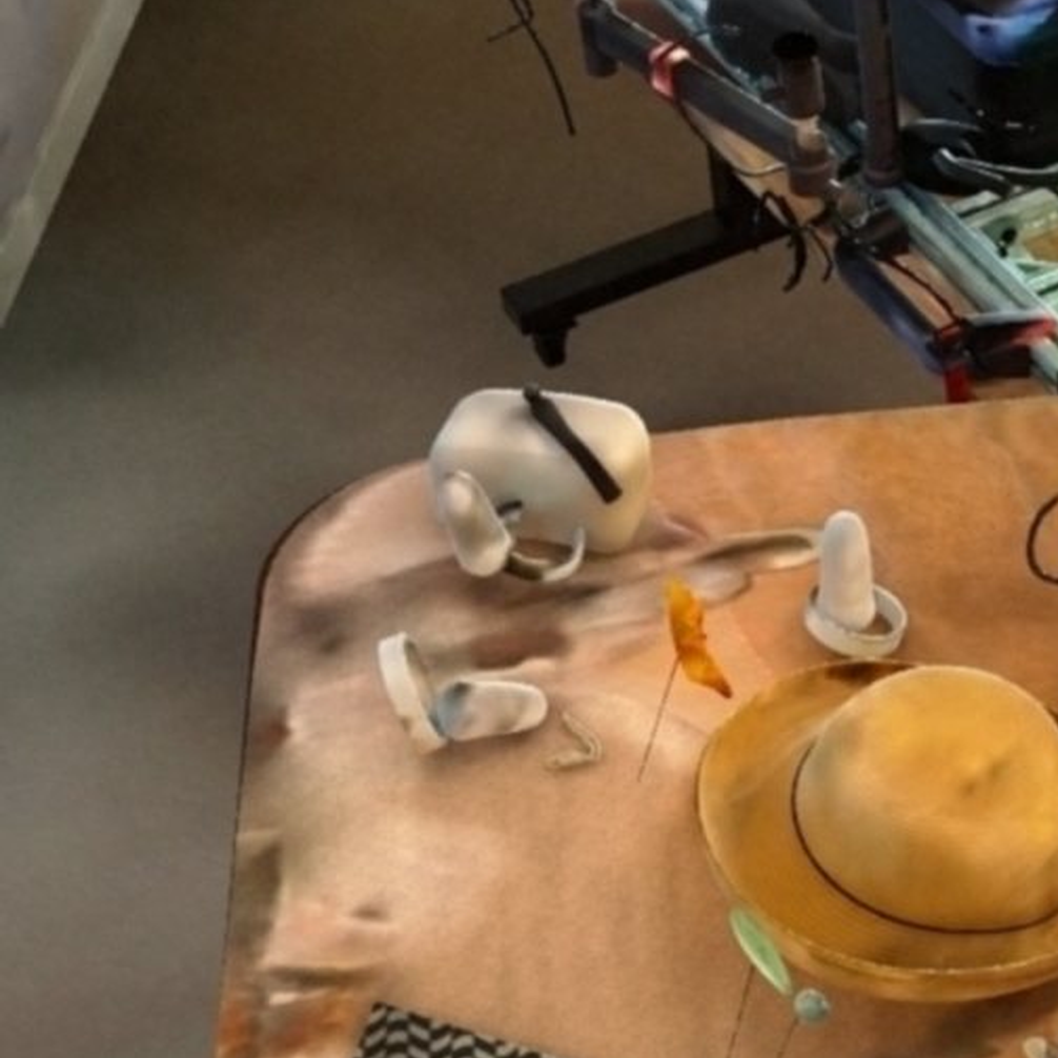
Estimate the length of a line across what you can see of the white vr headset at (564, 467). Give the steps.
Real size ≈ 16.6 cm
Endpoints: (433, 445), (651, 482)
Size in the image = √((651 − 433)² + (482 − 445)²) = 221 px
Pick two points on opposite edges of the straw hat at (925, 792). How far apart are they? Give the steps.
Real size ≈ 22.5 cm
Endpoints: (925, 664), (925, 1000)
Size in the image = 1000 − 664 = 336 px
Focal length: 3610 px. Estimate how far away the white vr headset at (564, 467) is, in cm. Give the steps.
Distance from the camera = focal length × real size / size in the image = 3610 × 16.6 / 221 = 271.2 cm
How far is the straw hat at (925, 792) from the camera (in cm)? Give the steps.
Distance from the camera = focal length × real size / size in the image = 3610 × 22.5 / 336 = 241.7 cm
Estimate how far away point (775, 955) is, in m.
2.219
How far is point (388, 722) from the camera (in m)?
2.580
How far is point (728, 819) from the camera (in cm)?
242.8
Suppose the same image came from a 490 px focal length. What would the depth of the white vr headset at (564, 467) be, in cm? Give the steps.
Distance from the camera = focal length × real size / size in the image = 490 × 16.6 / 221 = 36.8 cm
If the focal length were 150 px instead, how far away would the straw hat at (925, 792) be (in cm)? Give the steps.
Distance from the camera = focal length × real size / size in the image = 150 × 22.5 / 336 = 10.0 cm
